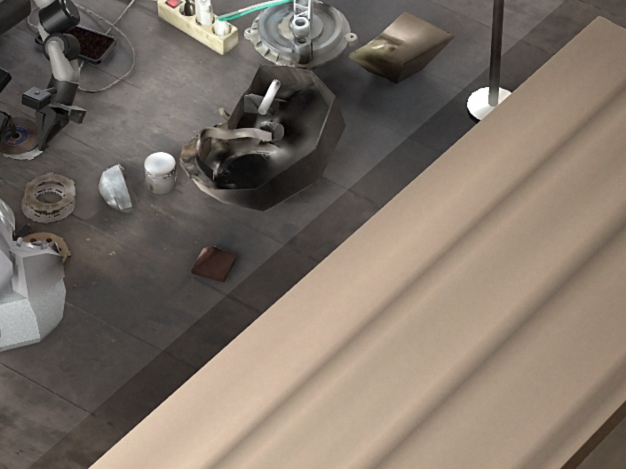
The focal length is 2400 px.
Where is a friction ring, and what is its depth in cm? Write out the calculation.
Position in the image: (65, 202)
Endpoints: (25, 192), (75, 192)
Span in the image = 75 - 25 = 50 px
Actual span ≈ 9.5 cm
Depth = focal length × actual span / span in the image = 2400 × 9.5 / 50 = 456.0 cm
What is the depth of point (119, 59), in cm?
480.0
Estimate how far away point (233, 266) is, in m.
4.40
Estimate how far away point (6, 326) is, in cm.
423.2
